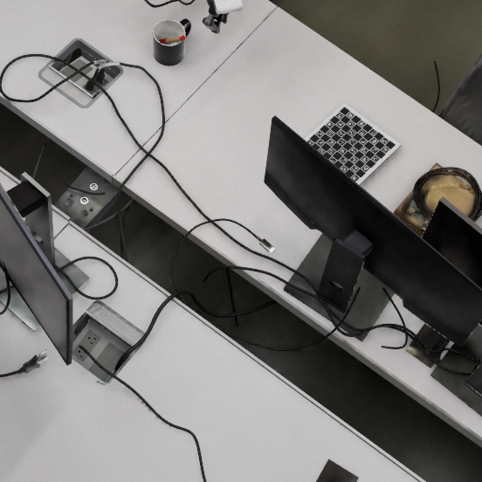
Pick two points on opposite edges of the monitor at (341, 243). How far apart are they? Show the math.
Physical span: about 60.9 cm
Edge pixels: (264, 179), (462, 346)
Apparent span = sqrt((462 - 264)^2 + (346 - 179)^2) = 259 px
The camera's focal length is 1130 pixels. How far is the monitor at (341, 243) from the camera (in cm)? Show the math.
Distance from the camera = focal length * physical span / apparent span = 1130 * 60.9 / 259 = 265.7 cm
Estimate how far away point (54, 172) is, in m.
3.550
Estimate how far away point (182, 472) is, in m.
2.502
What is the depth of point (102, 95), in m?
2.872
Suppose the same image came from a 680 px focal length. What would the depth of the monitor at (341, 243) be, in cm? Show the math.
Distance from the camera = focal length * physical span / apparent span = 680 * 60.9 / 259 = 159.9 cm
